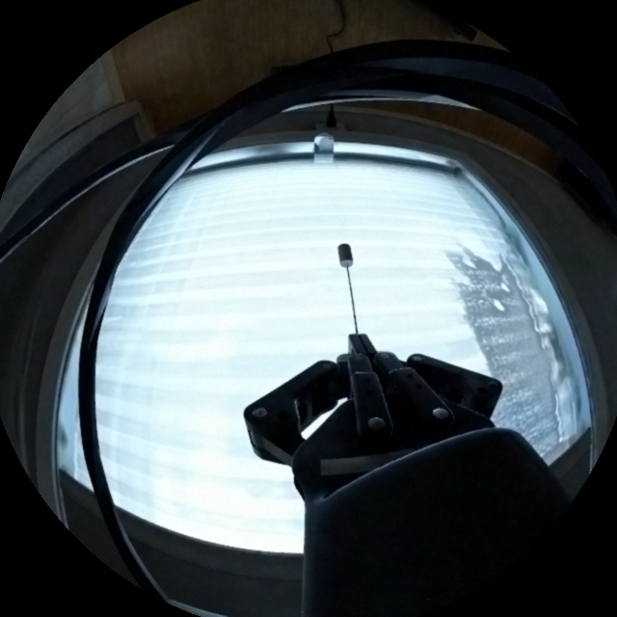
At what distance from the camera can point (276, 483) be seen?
139 millimetres

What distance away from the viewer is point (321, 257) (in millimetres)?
247

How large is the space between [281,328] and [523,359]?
287mm

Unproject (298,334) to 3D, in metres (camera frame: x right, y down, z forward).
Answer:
(-0.009, 0.023, 0.204)

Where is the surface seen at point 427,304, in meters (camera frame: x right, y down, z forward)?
(0.127, -0.005, 0.217)

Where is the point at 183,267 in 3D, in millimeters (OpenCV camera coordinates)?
(-155, -51, 248)

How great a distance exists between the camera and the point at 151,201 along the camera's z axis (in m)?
0.03

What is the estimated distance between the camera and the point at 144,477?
12.9 cm

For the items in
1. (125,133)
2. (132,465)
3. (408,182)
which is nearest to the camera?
(132,465)

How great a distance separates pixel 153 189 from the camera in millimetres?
30

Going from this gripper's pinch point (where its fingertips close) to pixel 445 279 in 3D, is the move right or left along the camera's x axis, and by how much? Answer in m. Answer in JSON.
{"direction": "right", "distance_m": 0.127}

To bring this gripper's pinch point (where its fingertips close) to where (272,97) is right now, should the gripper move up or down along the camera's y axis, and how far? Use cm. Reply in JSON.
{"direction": "up", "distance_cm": 5.7}

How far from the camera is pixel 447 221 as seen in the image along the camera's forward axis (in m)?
0.29

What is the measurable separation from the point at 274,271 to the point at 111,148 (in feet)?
2.73

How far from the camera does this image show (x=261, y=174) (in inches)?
15.16

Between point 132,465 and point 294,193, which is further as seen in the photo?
point 294,193

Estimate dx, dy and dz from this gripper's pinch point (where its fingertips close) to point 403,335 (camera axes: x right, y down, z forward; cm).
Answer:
(5.3, -0.4, 3.1)

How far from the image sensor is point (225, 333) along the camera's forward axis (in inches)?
8.08

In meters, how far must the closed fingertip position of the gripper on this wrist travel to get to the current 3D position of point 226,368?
0.12

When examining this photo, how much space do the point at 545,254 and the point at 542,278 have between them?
2.00 inches

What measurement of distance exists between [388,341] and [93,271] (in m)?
0.40

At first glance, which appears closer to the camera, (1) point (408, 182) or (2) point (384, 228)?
(2) point (384, 228)

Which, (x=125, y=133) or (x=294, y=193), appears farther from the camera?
(x=125, y=133)

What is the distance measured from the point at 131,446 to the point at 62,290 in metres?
0.32

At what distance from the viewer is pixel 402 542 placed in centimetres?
2.0

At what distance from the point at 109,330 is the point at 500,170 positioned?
1019 millimetres

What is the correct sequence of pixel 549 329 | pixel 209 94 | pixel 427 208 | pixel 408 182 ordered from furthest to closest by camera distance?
pixel 209 94 > pixel 408 182 > pixel 427 208 > pixel 549 329
